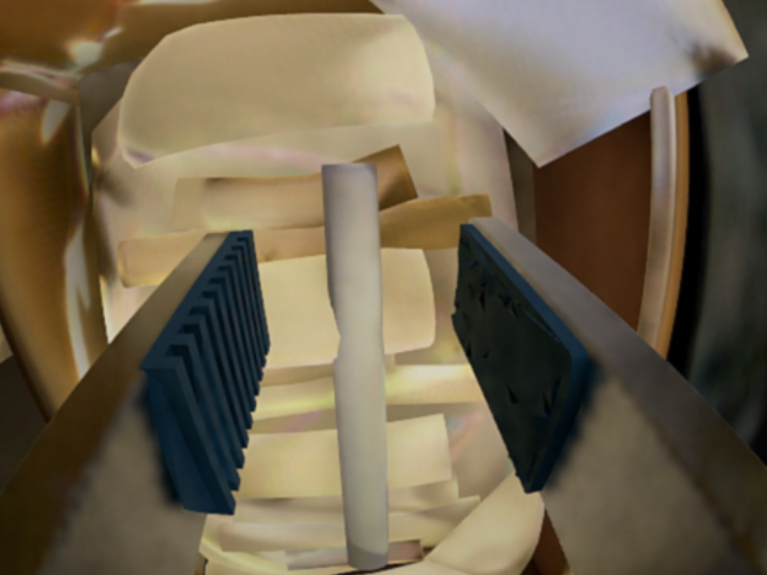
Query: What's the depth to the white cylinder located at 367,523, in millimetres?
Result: 132 millimetres
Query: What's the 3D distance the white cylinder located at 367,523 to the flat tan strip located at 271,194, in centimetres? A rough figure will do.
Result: 12 centimetres
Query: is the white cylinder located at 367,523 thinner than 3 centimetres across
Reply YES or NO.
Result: YES
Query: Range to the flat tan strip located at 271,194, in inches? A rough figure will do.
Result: 5 inches
